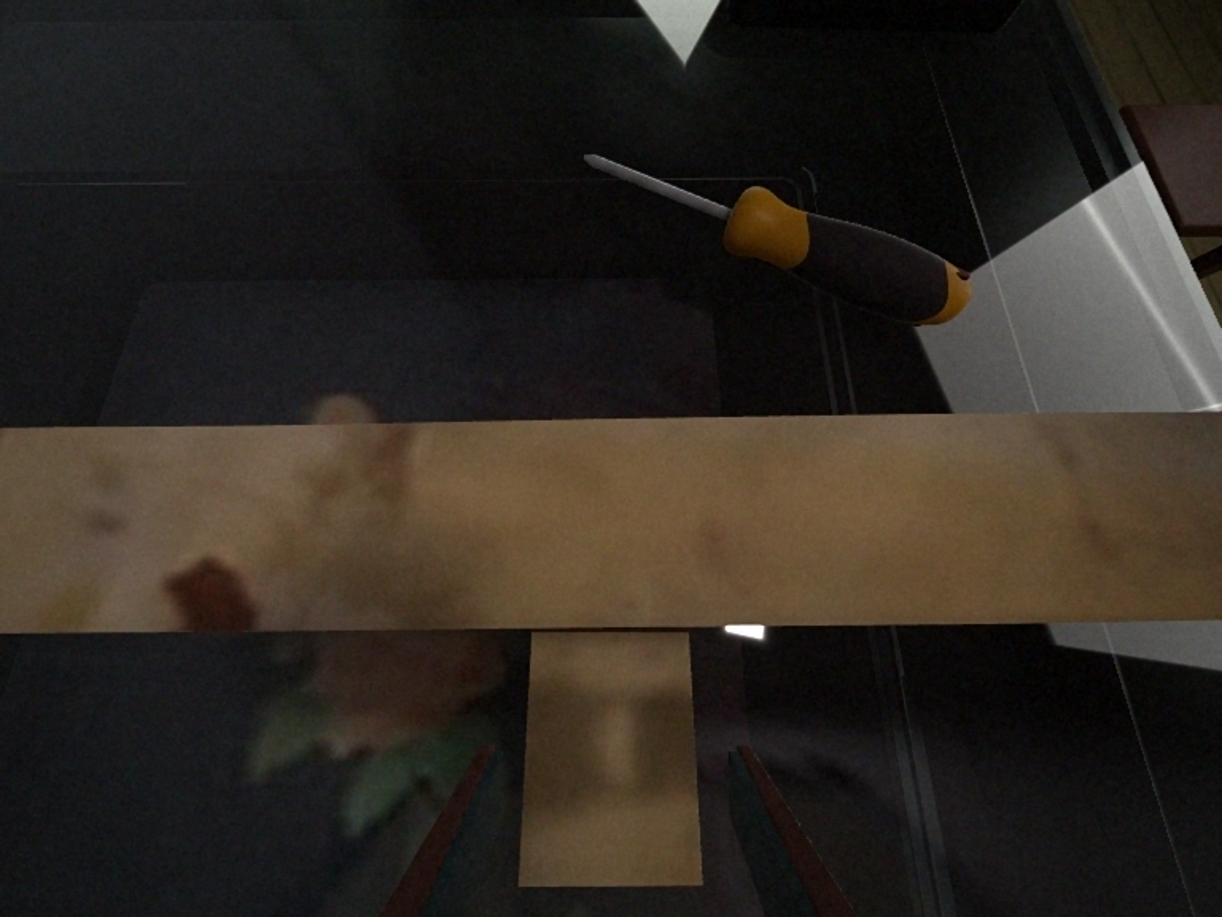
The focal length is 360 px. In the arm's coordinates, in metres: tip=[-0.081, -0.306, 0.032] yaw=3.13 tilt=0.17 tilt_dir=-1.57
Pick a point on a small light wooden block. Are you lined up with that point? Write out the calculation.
Small light wooden block: pixel (619, 741)
Spot straight below the gripper: (614, 745)
Error right in the picture ≈ 0.002 m
Error up in the picture ≈ 0.001 m
Picture right, in the arm's axes = (cos(yaw), sin(yaw)) = (cos(3.13), sin(3.13)) = (-1.000, 0.012)
Picture up, in the arm's axes = (-sin(yaw), cos(yaw)) = (-0.012, -1.000)
Move = error right × picture right + error up × picture up = 0.002 × (-1.000, 0.012) + 0.001 × (-0.012, -1.000) = (-0.002, -0.001) m
Goal = tip + move = (-0.081, -0.306) + (-0.002, -0.001) = (-0.083, -0.307) m
Distance to move = √((-0.002)² + (-0.001)²) = 0.002 m
Lined up (within 0.02 m)? 0.002 < 0.02, so yes
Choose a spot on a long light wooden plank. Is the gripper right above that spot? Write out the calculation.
Long light wooden plank: pixel (105, 567)
Spot straight below the gripper: (614, 745)
Error right in the picture ≈ -0.191 m
Error up in the picture ≈ 0.061 m
Picture right, in the arm's axes = (cos(yaw), sin(yaw)) = (cos(3.13), sin(3.13)) = (-1.000, 0.012)
Picture up, in the arm's axes = (-sin(yaw), cos(yaw)) = (-0.012, -1.000)
Move = error right × picture right + error up × picture up = -0.191 × (-1.000, 0.012) + 0.061 × (-0.012, -1.000) = (0.190, -0.063) m
Goal = tip + move = (-0.081, -0.306) + (0.190, -0.063) = (0.109, -0.369) m
Distance to move = √(0.190² + (-0.063)²) = 0.200 m
Lined up (within 0.02 m)? 0.200 ≥ 0.02, so no
